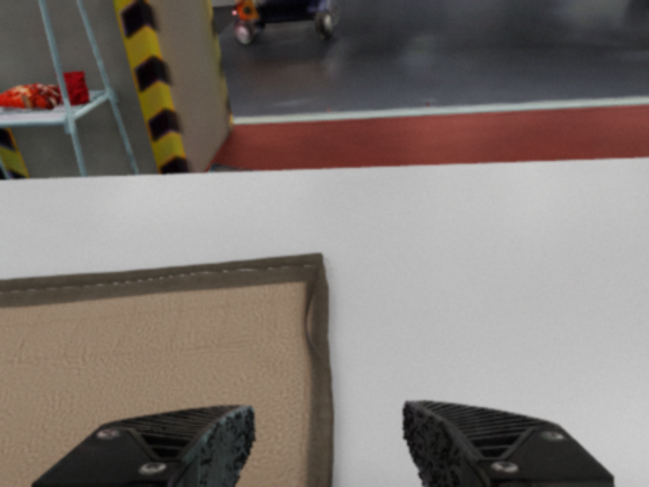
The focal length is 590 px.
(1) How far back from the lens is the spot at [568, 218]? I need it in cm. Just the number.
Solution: 41.4
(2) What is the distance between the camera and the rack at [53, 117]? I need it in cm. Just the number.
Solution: 186.7
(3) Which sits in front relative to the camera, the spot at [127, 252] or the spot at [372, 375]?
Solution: spot at [372, 375]
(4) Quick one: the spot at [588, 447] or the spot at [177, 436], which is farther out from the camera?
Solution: spot at [588, 447]
